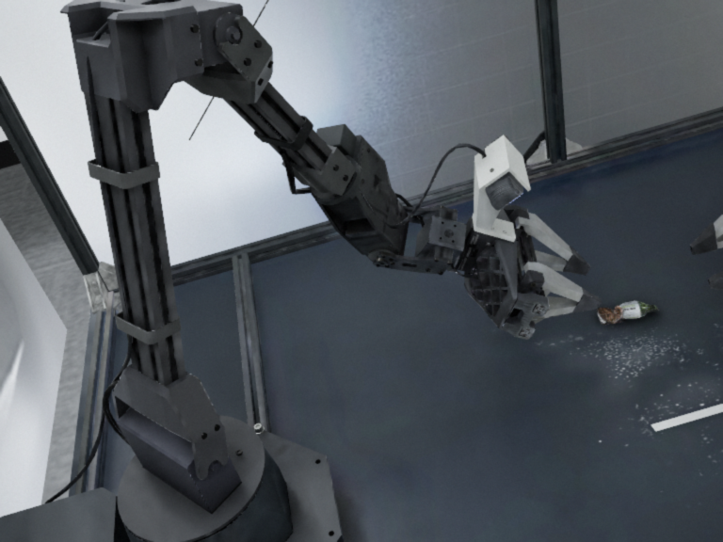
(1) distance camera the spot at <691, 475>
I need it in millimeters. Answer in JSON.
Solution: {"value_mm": 706}
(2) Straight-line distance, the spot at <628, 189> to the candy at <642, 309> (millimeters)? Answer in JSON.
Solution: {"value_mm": 228}
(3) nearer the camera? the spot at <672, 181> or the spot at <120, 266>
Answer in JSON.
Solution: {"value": "spot at <120, 266>"}
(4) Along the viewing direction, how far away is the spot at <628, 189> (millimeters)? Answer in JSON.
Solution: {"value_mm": 1025}
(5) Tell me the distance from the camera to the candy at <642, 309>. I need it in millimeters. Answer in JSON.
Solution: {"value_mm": 849}
